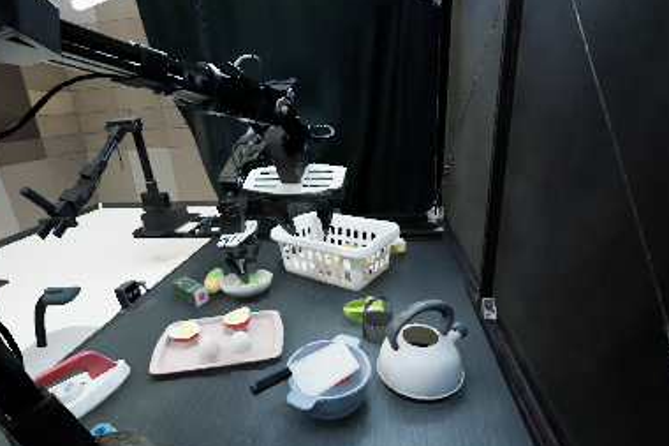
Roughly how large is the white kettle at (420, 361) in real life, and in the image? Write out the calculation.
Actual size ≈ 14.1 cm
Edge pixels: (416, 403), (427, 300)
Apparent size = sqrt((427 - 416)^2 + (403 - 300)^2) = 104 px
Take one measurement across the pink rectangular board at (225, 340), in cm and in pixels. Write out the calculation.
Actual size ≈ 22.4 cm
Edge pixels: (155, 350), (283, 333)
Apparent size = sqrt((283 - 155)^2 + (350 - 333)^2) = 129 px
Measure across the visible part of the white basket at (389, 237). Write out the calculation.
Actual size ≈ 26.7 cm
Edge pixels: (278, 241), (388, 258)
Apparent size = sqrt((388 - 278)^2 + (258 - 241)^2) = 111 px
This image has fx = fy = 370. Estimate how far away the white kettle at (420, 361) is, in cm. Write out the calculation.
Depth = focal length * actual size / apparent size = 370 * 14.1 / 104 = 50.2 cm
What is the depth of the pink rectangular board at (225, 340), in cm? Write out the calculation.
Depth = focal length * actual size / apparent size = 370 * 22.4 / 129 = 64.2 cm
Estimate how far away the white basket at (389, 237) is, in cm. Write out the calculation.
Depth = focal length * actual size / apparent size = 370 * 26.7 / 111 = 89.0 cm
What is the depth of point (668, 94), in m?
0.262
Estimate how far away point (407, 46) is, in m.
1.092
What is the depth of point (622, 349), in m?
0.314
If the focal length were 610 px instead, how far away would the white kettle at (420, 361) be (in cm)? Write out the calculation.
Depth = focal length * actual size / apparent size = 610 * 14.1 / 104 = 82.7 cm
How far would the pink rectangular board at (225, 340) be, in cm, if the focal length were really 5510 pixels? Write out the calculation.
Depth = focal length * actual size / apparent size = 5510 * 22.4 / 129 = 956.8 cm
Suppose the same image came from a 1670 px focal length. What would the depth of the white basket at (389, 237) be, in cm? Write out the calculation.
Depth = focal length * actual size / apparent size = 1670 * 26.7 / 111 = 401.7 cm
